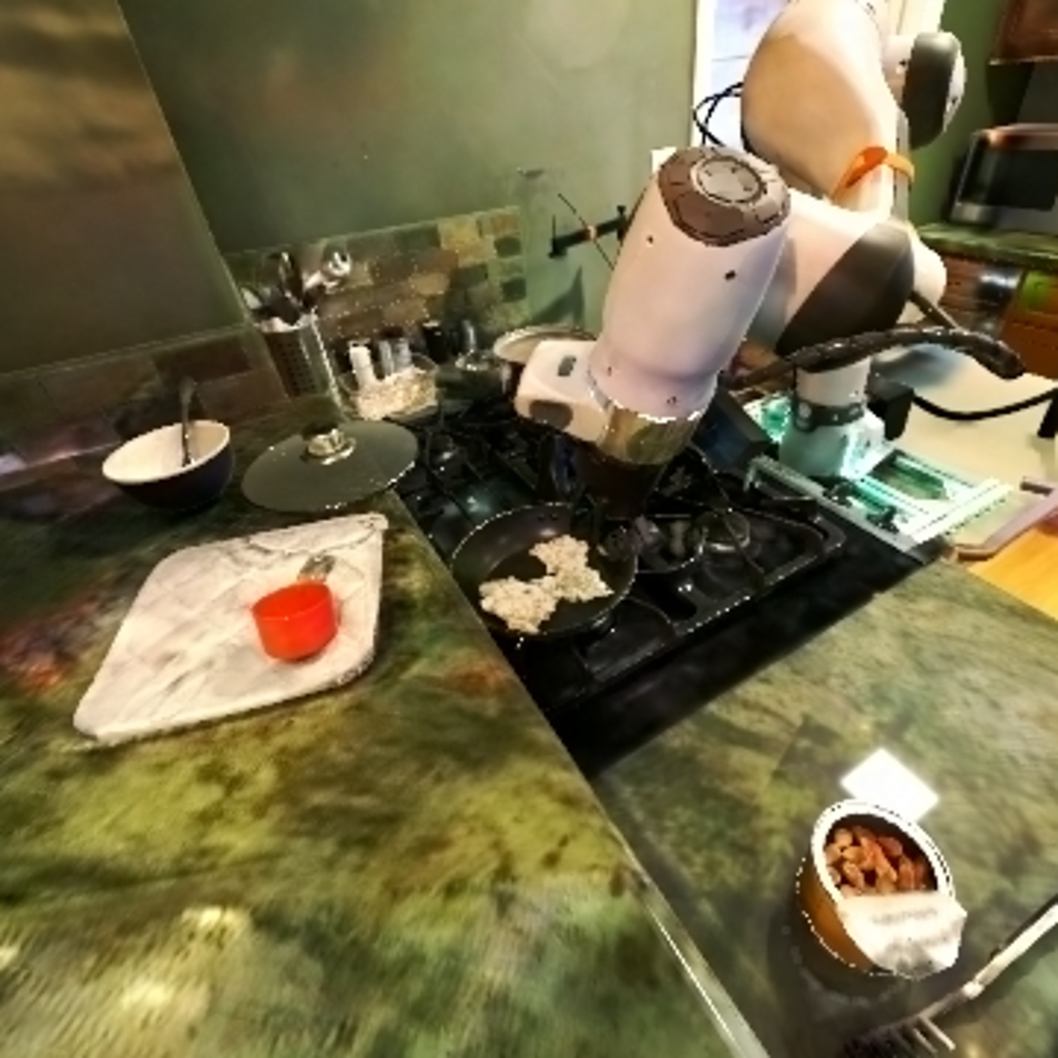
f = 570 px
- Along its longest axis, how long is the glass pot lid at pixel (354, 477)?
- about 18.8 centimeters
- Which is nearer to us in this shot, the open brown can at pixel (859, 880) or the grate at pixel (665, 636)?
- the open brown can
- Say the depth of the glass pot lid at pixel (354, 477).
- about 59.6 centimeters
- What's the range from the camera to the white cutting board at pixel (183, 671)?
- about 41.5 centimeters
